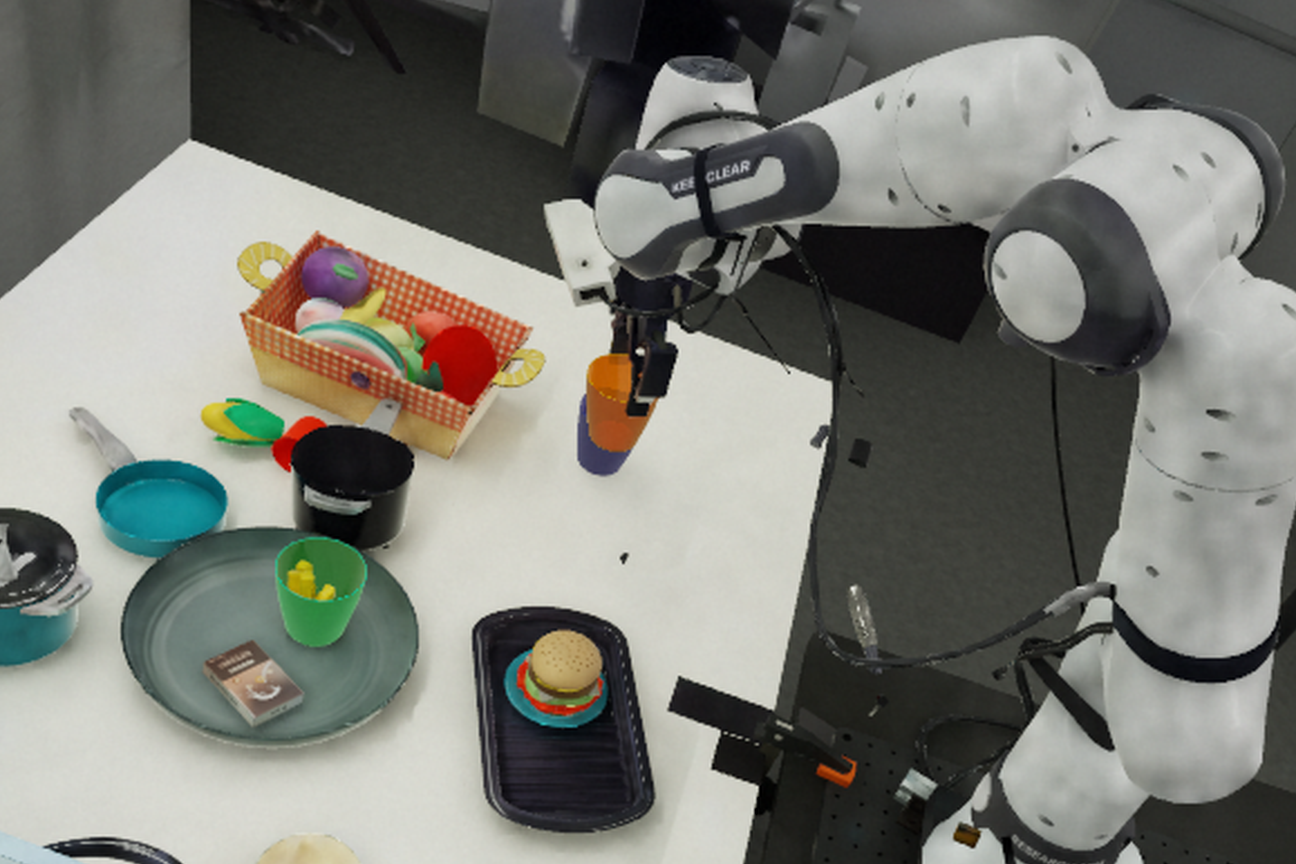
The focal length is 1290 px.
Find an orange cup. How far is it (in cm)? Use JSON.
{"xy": [605, 421], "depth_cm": 130.2}
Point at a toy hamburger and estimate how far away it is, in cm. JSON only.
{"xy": [553, 679], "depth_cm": 119.0}
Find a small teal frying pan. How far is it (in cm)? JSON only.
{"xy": [128, 502], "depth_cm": 124.1}
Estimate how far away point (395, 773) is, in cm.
113.8
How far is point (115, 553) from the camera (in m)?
1.199
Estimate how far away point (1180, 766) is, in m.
0.873
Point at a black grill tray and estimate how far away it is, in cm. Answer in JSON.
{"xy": [580, 789], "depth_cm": 118.5}
